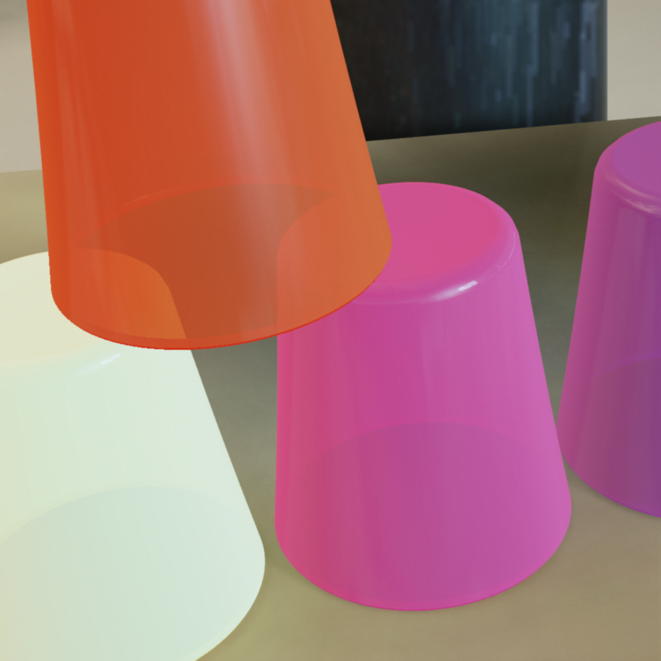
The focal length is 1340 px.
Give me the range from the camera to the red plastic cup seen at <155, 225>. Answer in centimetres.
It's 26.8 cm away.

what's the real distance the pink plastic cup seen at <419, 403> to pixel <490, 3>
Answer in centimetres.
About 30.8 cm apart.

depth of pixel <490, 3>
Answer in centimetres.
I'd say 56.6 cm.

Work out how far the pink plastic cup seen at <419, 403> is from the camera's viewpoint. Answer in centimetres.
30.3 cm or so.

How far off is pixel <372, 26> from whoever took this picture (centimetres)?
About 57.6 cm.

